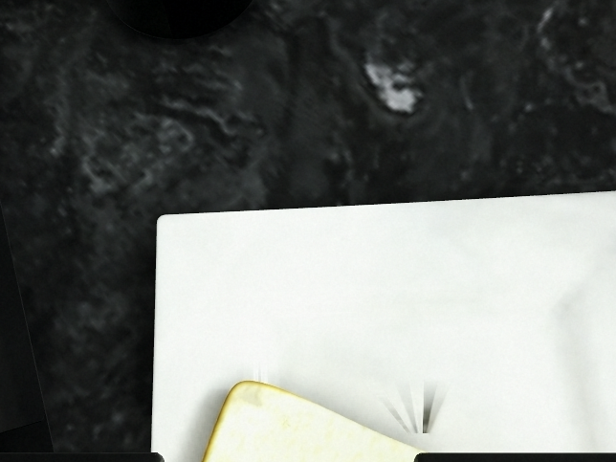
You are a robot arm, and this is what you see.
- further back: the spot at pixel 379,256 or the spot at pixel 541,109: spot at pixel 541,109
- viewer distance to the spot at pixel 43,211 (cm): 26.2
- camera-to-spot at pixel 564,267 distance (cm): 23.9
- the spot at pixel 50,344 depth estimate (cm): 24.1
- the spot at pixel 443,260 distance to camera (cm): 23.9
